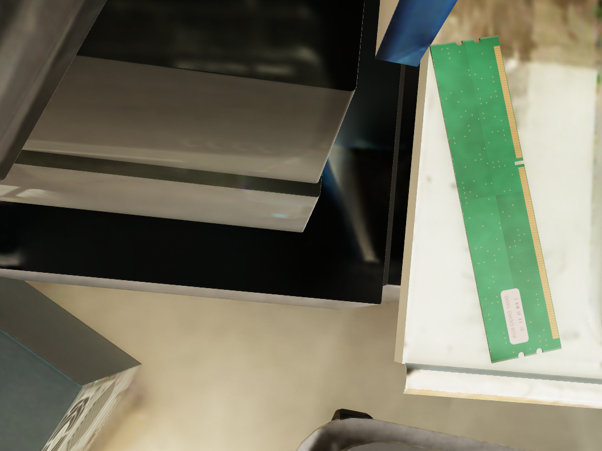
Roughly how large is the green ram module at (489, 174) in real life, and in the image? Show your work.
True size ≈ 13.3 cm
Opposite edges: (463, 39), (526, 356)
Apparent size = √((526 - 463)² + (356 - 39)²) = 323 px
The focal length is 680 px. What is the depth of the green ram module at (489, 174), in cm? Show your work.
Distance = focal length · true size / apparent size = 680 · 13.3 / 323 = 28.0 cm
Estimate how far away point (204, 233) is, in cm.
63.3
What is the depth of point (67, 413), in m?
0.618
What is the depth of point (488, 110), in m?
0.286
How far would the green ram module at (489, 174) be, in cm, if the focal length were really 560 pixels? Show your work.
Distance = focal length · true size / apparent size = 560 · 13.3 / 323 = 23.1 cm
